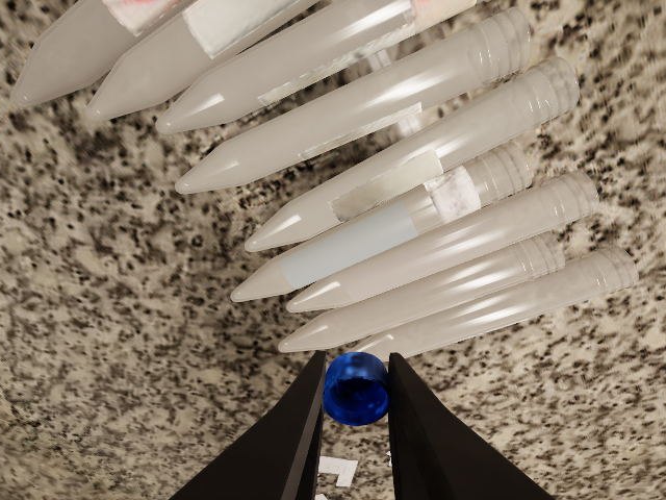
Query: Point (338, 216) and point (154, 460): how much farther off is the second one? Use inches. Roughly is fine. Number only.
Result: 4
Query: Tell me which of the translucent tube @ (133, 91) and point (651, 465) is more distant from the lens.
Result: point (651, 465)
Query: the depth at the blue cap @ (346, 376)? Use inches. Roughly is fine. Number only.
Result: 4
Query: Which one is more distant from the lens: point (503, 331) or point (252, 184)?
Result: point (503, 331)
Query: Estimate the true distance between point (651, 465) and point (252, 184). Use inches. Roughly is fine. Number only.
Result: 10
